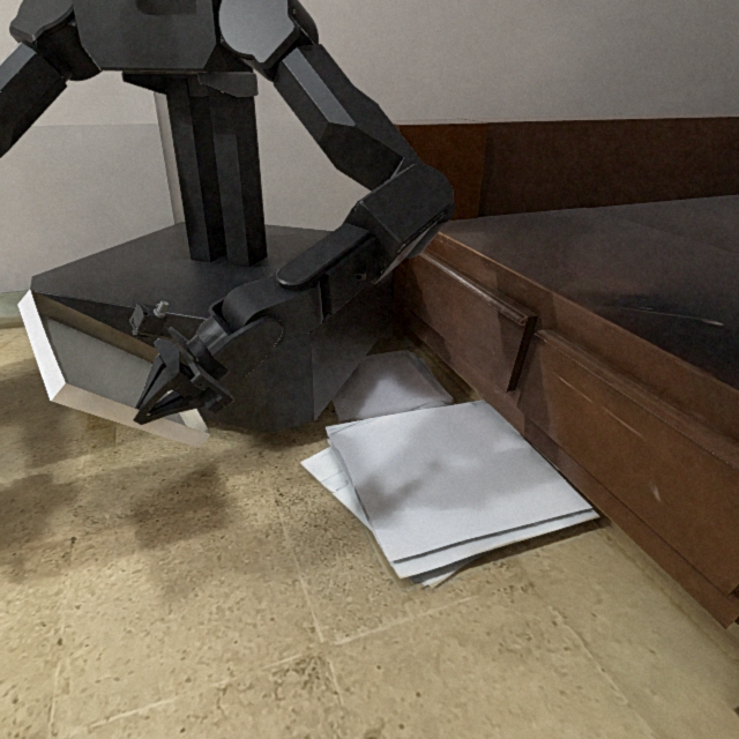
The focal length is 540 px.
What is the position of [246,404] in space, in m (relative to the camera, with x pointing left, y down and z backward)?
(0.218, 0.062, -0.963)

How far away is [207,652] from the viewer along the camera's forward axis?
2.153 ft

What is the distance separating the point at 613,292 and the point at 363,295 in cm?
49.6

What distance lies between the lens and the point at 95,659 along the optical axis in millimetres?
647

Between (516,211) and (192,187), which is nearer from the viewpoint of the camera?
(192,187)

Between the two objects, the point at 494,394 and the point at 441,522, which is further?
the point at 494,394

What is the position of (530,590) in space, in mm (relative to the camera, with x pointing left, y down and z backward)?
(-219, 301, -740)

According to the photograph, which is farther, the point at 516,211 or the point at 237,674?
the point at 516,211

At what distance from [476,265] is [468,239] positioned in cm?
11.0

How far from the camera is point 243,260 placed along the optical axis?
114.1 cm

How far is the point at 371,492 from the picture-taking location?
86.3 cm

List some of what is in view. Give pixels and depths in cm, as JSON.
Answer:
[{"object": "box lid", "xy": [62, 344], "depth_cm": 66.9}, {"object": "white rectangular board", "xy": [443, 480], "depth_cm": 88.4}, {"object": "brown cabinet drawer", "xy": [504, 331], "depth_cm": 97.7}]

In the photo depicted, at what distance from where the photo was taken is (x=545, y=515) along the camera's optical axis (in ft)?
2.694

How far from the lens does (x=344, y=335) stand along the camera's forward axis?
1091mm

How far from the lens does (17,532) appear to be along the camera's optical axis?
0.824m

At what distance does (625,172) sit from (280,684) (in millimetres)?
1471

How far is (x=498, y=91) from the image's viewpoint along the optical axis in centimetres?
166.9

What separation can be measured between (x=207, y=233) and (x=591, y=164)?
99.7 centimetres
